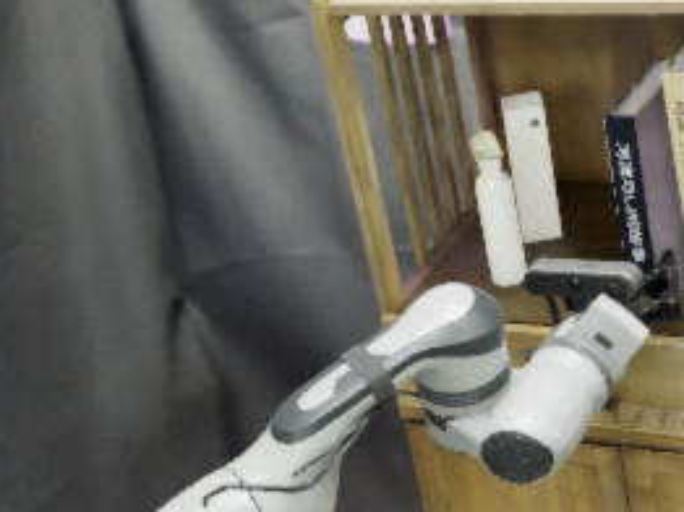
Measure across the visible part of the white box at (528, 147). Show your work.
Real size: about 18.2 cm
Edge pixels: (520, 94), (543, 240)
Size in pixels = sqrt((543 - 520)^2 + (240 - 94)^2) = 148 px
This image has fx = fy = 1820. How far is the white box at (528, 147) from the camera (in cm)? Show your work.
Depth = focal length * real size / size in pixels = 1820 * 18.2 / 148 = 223.8 cm
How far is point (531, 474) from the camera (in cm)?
177.0
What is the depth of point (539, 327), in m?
2.053
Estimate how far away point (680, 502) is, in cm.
209.3
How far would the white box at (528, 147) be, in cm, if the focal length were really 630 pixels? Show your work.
Depth = focal length * real size / size in pixels = 630 * 18.2 / 148 = 77.5 cm
